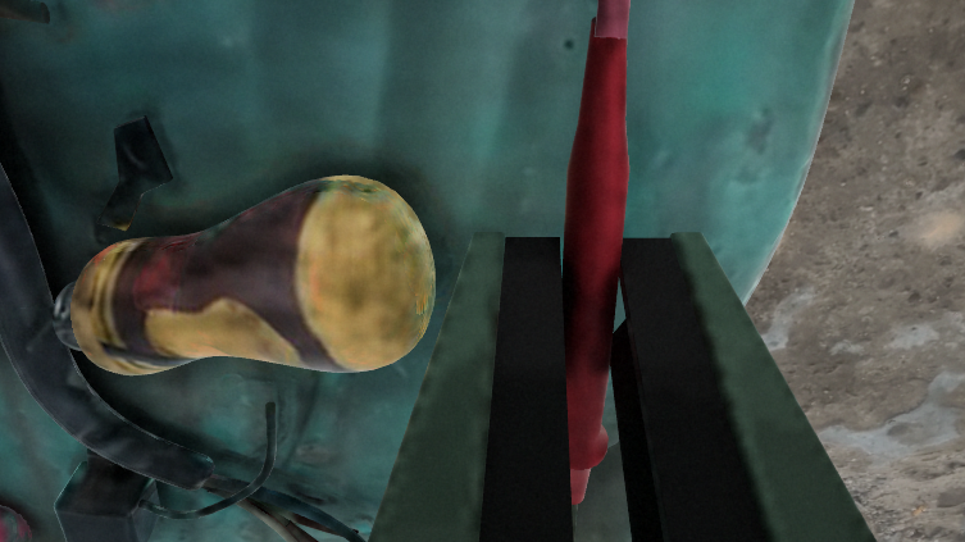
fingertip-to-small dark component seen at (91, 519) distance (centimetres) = 16.4
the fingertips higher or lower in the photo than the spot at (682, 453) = higher
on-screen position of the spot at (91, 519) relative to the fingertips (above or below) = below
